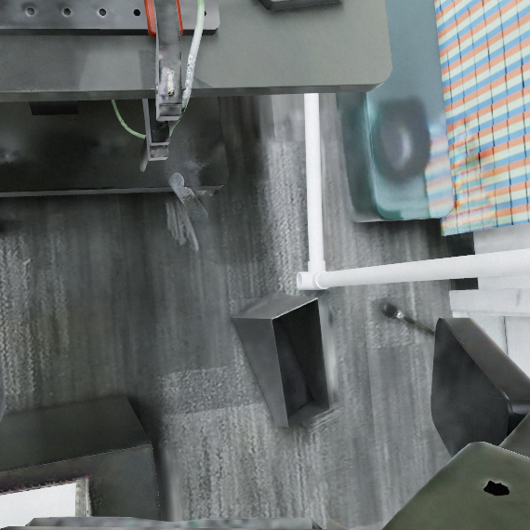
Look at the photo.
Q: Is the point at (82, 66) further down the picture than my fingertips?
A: no
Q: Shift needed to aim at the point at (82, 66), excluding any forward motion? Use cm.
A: 12.8 centimeters to the left / 6.8 centimeters up
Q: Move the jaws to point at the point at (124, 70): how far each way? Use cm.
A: 9.8 centimeters to the left / 6.6 centimeters up
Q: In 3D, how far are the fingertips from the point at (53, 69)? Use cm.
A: roughly 40.4 centimeters
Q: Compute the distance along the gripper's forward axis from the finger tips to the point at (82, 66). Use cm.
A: roughly 37.7 centimeters
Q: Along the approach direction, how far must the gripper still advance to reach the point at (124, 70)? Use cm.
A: roughly 38.4 centimeters
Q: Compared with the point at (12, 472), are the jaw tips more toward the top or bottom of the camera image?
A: top
